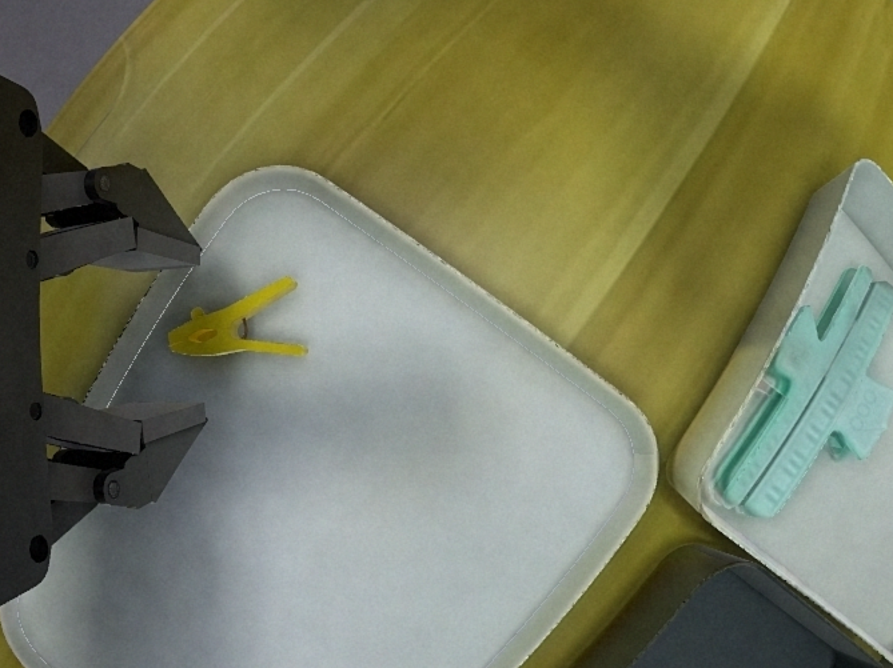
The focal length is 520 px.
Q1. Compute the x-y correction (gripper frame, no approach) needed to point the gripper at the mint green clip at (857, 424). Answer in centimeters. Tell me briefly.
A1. Move the gripper 28.9 centimeters right and 4.3 centimeters down.

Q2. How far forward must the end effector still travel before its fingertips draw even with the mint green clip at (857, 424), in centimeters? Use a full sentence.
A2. The remaining forward travel before the fingers are even with the mint green clip at (857, 424) is 5.0 centimeters.

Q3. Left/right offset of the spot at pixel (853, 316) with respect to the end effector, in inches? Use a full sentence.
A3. The lateral shift required before the jaws line up with the spot at pixel (853, 316) is 11.6 inches right.

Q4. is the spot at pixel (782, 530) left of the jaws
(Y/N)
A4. N

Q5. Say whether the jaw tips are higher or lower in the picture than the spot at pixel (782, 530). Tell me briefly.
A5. In the picture, the jaw tips appear higher than the spot at pixel (782, 530).

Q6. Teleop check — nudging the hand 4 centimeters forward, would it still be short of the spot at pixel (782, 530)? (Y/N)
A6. Y

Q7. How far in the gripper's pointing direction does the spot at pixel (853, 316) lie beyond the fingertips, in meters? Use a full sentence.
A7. The along-axis distance from the fingertips to the spot at pixel (853, 316) works out to 0.063 meters.

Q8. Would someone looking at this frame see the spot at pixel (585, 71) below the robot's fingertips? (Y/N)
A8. N.

